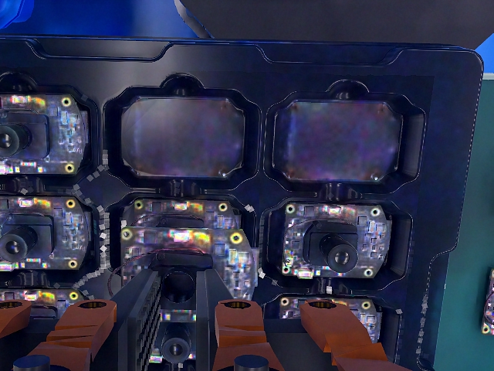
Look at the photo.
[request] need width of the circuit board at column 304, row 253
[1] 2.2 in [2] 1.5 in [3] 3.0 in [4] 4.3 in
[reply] 1
